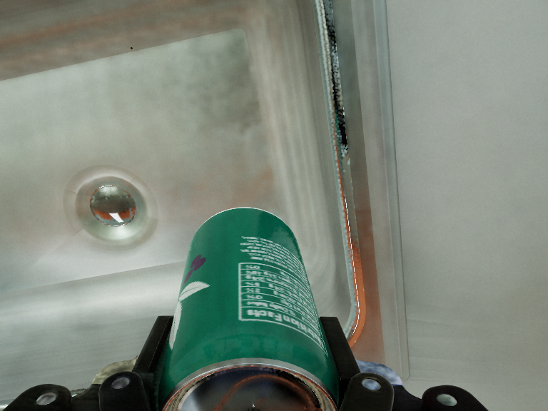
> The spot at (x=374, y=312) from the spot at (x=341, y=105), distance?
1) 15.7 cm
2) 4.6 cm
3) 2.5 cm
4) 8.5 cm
1
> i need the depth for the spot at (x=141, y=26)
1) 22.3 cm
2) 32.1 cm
2
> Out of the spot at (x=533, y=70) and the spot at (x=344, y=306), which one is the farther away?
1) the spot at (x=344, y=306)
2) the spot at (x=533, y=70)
1
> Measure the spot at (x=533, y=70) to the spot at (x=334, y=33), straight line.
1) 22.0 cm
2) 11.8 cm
2
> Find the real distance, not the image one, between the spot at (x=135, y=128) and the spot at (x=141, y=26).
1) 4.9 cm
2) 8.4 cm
2
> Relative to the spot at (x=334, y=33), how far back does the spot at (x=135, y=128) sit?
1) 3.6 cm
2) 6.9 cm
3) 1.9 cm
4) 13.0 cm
4
